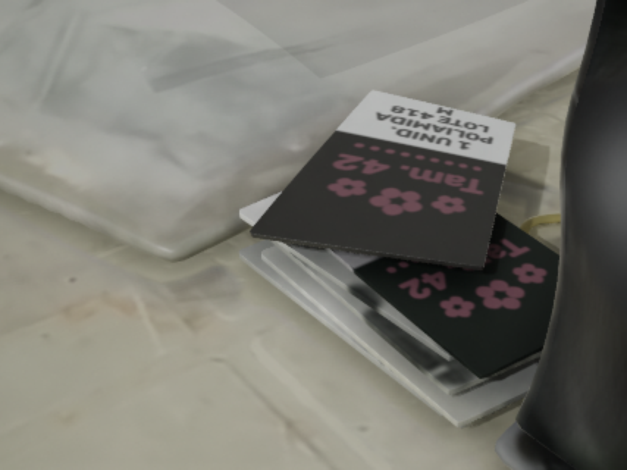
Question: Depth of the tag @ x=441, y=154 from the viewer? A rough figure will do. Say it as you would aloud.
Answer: ten inches

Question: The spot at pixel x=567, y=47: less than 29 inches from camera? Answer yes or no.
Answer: yes

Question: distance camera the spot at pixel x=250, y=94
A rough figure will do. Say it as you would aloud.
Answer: twelve inches

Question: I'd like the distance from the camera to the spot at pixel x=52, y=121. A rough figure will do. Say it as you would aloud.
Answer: twelve inches

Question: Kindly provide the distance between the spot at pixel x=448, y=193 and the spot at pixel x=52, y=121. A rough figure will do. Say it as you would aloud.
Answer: four inches

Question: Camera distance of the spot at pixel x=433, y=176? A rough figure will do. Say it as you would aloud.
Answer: ten inches

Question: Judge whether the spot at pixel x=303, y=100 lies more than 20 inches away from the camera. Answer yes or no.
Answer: no

